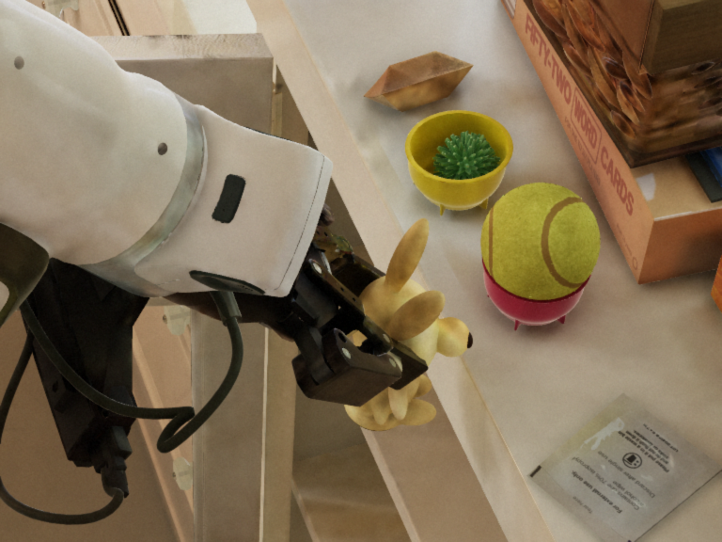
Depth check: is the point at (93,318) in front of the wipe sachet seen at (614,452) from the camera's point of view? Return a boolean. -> True
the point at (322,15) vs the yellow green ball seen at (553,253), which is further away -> point at (322,15)
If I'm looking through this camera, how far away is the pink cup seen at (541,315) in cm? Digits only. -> 107.2
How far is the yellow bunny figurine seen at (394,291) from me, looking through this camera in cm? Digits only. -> 101.5
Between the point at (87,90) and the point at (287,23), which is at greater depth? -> point at (287,23)
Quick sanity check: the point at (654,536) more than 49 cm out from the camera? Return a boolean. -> True
